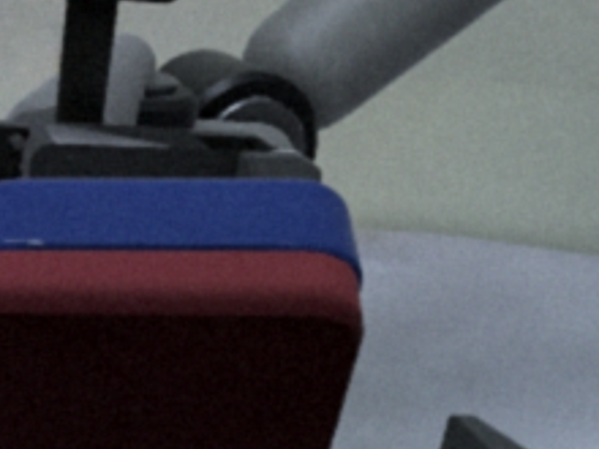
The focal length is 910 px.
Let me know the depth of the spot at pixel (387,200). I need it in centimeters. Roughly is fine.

71cm.

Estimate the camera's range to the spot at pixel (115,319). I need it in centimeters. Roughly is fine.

11cm.

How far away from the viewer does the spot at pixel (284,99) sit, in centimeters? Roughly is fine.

37cm.

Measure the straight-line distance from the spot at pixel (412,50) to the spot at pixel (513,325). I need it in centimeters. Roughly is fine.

30cm.

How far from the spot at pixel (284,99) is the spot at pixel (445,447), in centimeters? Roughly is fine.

27cm.

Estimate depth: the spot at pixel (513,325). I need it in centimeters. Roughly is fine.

64cm.

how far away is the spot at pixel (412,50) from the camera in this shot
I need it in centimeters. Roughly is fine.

39cm.

